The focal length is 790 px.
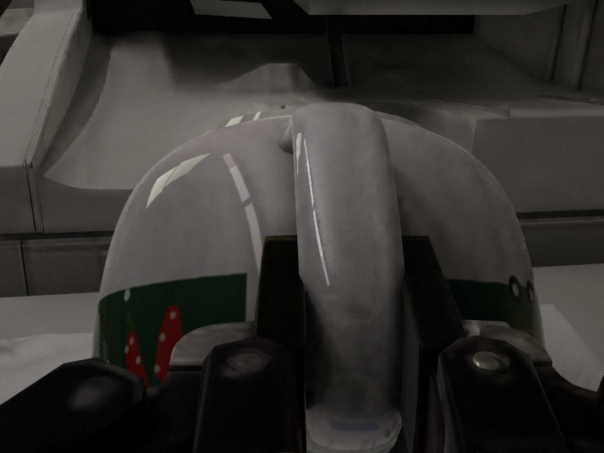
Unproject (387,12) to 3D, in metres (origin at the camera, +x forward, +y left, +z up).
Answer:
(0.528, -0.057, 0.143)

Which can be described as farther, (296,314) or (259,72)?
(259,72)

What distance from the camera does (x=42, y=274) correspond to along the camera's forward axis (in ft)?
1.199

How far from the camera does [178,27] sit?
680 millimetres

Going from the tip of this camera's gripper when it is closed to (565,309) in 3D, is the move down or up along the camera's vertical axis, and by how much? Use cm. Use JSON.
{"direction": "down", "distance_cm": 2.7}

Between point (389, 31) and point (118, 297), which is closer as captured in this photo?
point (118, 297)

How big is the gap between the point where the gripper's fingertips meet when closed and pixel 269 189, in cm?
3.2

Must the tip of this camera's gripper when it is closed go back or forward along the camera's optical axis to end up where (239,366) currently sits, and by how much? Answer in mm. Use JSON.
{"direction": "back", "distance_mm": 47}

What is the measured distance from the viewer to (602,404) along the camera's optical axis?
9.5 centimetres

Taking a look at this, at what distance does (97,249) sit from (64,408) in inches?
11.11

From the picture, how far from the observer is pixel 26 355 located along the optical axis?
1.010 feet

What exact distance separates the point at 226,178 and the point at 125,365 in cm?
4.6

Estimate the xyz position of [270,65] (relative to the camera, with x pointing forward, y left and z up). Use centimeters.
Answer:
(52.7, 2.1, 10.8)

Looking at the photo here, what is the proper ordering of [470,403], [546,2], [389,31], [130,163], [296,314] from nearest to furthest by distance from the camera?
[470,403] → [296,314] → [130,163] → [546,2] → [389,31]

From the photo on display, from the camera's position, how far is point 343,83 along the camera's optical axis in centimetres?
55.1

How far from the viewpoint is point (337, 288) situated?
12.2 centimetres

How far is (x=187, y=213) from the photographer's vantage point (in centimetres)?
17.2

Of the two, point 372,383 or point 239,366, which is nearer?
point 239,366

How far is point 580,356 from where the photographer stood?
1.062 feet

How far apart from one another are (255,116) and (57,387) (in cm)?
11.2

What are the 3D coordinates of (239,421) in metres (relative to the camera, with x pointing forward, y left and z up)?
(0.088, 0.007, -0.022)

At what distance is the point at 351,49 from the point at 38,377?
0.439 metres

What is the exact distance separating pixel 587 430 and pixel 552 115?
31.0cm

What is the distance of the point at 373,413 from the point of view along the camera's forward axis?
4.97 inches

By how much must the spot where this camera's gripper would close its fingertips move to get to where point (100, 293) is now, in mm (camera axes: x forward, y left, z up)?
(51, 59, -7)

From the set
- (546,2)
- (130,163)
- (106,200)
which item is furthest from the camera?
(546,2)

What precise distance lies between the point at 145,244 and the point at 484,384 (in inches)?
4.00
